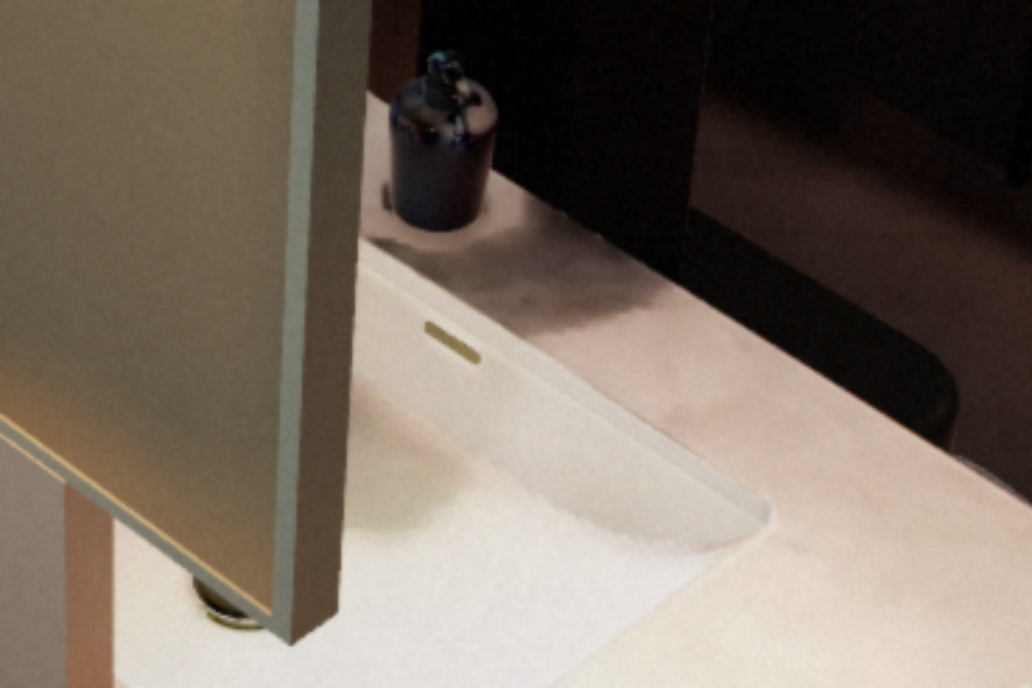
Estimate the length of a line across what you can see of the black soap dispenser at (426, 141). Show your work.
Real span ≈ 6.6 cm
Edge pixels: (388, 141), (494, 141)
Span in the image = 494 − 388 = 106 px
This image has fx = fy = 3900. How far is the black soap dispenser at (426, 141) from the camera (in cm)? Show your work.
Depth = focal length × real span ÷ span in the image = 3900 × 6.6 ÷ 106 = 242.8 cm
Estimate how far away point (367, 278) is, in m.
2.479
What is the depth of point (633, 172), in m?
2.957
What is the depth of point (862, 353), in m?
3.132
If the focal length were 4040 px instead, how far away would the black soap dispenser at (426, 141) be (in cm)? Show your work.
Depth = focal length × real span ÷ span in the image = 4040 × 6.6 ÷ 106 = 251.5 cm
